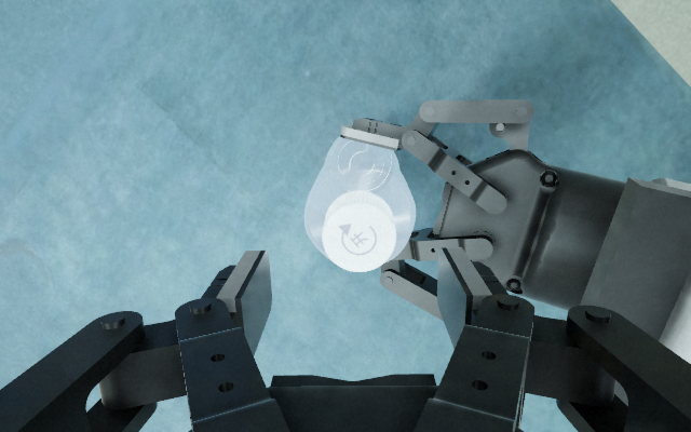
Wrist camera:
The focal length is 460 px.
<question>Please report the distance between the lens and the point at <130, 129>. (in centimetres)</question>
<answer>36.6 centimetres</answer>
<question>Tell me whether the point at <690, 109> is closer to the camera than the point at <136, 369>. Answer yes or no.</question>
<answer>No</answer>
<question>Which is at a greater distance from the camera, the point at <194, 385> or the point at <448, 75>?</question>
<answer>The point at <448, 75></answer>
